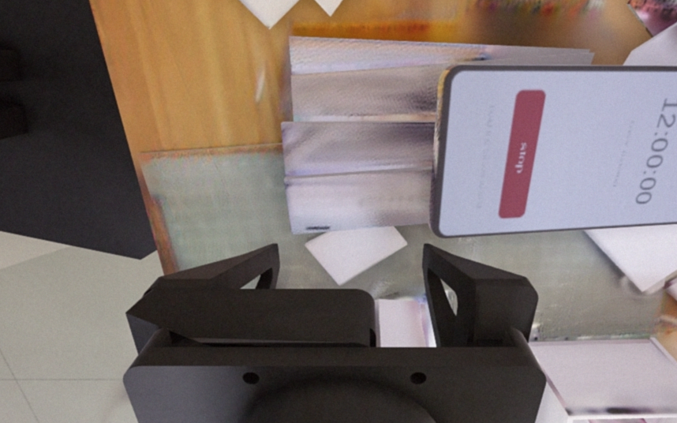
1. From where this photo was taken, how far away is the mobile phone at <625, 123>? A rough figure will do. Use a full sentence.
The mobile phone at <625, 123> appears at a camera distance of 15 centimetres.
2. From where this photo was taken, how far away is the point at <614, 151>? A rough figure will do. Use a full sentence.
The point at <614, 151> appears at a camera distance of 15 centimetres.
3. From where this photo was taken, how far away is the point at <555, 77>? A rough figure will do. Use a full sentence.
The point at <555, 77> appears at a camera distance of 14 centimetres.
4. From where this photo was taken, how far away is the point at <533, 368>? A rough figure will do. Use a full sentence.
The point at <533, 368> appears at a camera distance of 8 centimetres.
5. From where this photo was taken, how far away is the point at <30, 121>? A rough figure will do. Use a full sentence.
The point at <30, 121> appears at a camera distance of 69 centimetres.
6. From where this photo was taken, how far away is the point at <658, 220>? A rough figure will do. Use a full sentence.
The point at <658, 220> appears at a camera distance of 17 centimetres.
